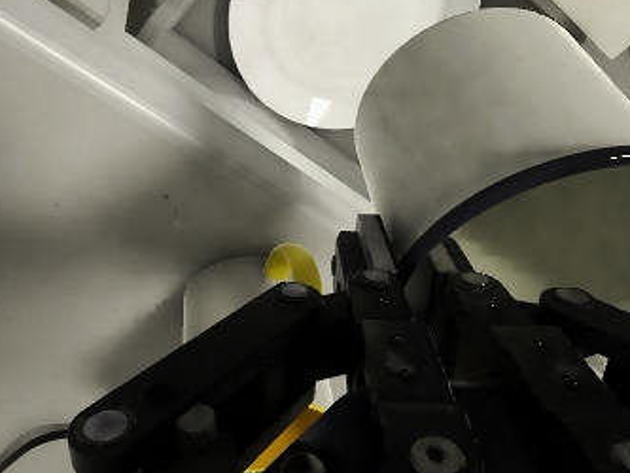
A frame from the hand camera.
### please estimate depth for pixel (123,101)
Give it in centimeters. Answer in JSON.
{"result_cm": 24.6}

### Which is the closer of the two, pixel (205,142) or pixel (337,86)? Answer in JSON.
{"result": "pixel (205,142)"}

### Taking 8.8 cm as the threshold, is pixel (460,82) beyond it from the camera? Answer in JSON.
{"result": true}

